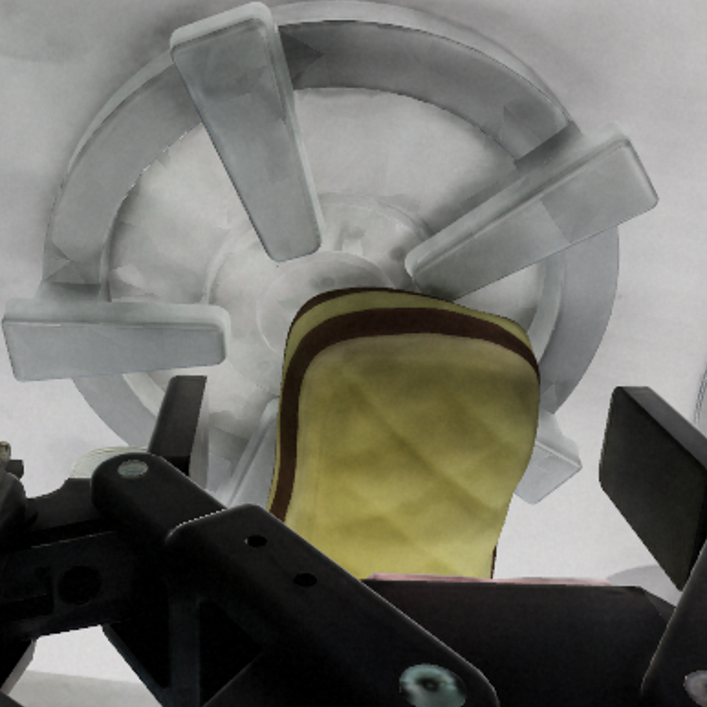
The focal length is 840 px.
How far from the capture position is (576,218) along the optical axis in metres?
0.17

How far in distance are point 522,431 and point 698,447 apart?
28mm

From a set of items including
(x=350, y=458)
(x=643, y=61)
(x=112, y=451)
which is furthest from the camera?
(x=643, y=61)

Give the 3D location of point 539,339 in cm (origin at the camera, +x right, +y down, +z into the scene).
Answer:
(4.4, -0.3, 20.7)

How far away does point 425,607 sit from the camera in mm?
96

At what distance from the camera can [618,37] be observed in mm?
173

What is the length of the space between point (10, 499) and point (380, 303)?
0.08m

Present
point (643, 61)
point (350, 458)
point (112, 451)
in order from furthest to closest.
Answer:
1. point (643, 61)
2. point (350, 458)
3. point (112, 451)

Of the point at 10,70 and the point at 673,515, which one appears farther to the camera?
the point at 10,70

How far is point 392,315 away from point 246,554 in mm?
71

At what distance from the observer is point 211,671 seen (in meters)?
0.10

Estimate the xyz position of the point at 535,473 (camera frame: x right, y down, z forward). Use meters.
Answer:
(0.044, 0.029, 0.207)

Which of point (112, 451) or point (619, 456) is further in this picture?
point (619, 456)

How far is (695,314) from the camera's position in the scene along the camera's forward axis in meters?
0.21

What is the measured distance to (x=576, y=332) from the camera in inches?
7.91

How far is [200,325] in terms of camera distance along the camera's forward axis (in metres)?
0.18

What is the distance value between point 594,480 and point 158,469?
0.540ft

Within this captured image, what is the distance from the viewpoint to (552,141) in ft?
0.56

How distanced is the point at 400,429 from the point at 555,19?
0.09m

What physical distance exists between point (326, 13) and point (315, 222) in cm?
3.9

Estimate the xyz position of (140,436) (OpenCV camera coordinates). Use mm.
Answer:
(-55, 22, 212)

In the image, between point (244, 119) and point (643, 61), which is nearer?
point (244, 119)

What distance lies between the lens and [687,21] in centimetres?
17.2
